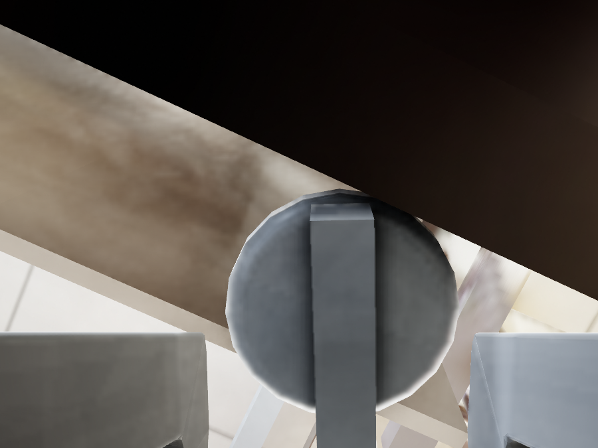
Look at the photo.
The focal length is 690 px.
farther one between the stove knob at (319, 271) and the point at (538, 344): stove knob at (319, 271)
spatial distance the stove knob at (319, 271) to the point at (308, 287) (inches): 0.4
the point at (194, 439) range from camera (inches): 2.9
lens-to-point at (308, 287) distance (inches): 3.8
the point at (402, 368) depth (from camera) (inches): 3.9
